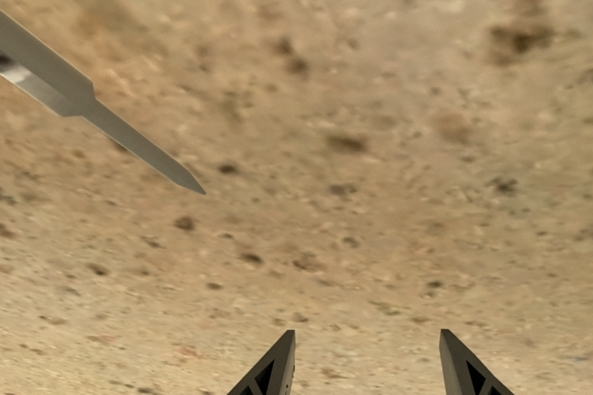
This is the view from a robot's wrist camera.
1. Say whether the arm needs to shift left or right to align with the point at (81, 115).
Left
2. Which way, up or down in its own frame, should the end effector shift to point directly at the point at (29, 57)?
Up
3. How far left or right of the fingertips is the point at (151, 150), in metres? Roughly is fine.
Left 0.04 metres
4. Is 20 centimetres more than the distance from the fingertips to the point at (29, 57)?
Yep
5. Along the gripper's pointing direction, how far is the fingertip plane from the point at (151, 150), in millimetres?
28 millimetres
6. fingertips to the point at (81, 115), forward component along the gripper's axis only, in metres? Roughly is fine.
0.02 metres
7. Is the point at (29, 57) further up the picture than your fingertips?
Yep
